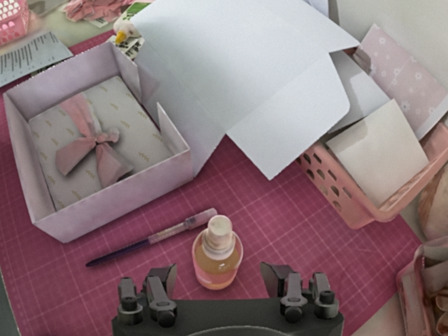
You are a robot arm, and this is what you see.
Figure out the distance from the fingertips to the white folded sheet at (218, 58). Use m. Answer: 0.251
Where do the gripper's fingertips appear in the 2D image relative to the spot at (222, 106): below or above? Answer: below
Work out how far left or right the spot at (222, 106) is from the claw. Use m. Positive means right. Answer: 0.009
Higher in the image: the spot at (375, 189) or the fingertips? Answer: the spot at (375, 189)
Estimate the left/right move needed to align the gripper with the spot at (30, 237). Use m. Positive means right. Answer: -0.216
